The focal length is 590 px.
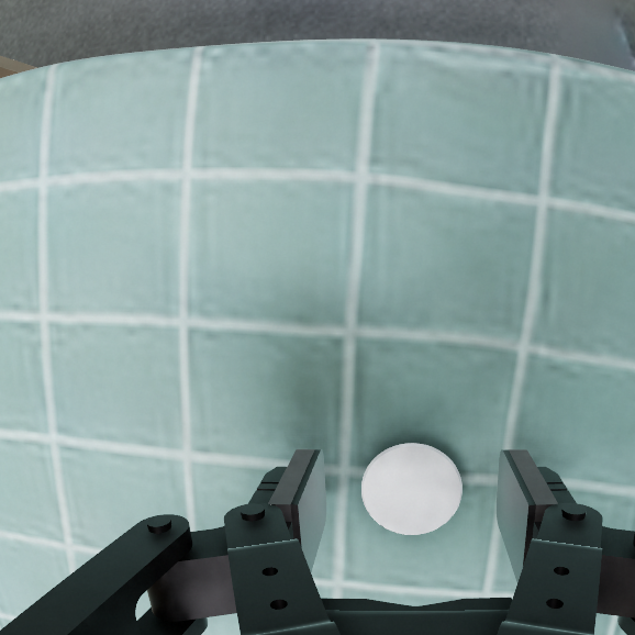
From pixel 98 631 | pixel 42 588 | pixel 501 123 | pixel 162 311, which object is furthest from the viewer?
pixel 42 588

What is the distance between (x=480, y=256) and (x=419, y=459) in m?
0.057

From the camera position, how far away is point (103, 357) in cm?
17.0

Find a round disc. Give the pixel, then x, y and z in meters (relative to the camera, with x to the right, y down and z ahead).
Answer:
(398,482), at (0.022, 0.045, 0.156)

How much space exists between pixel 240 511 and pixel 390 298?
70 mm

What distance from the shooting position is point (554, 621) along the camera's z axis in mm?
64

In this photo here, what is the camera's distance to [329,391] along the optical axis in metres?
0.161

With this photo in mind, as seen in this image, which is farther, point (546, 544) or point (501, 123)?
point (501, 123)

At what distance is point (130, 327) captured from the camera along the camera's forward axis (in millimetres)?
167

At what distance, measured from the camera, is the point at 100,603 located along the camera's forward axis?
0.083 meters

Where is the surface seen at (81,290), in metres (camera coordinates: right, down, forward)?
(-0.070, -0.010, 0.168)

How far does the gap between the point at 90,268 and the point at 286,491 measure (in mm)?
91

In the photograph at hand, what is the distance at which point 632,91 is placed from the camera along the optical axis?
137 millimetres

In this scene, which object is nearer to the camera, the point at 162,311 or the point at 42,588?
the point at 162,311

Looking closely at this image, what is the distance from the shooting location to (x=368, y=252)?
155 mm

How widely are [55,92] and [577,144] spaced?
149 millimetres

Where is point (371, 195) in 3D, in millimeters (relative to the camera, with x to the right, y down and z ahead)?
(13, -32, 152)

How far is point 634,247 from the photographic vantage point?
0.143 metres
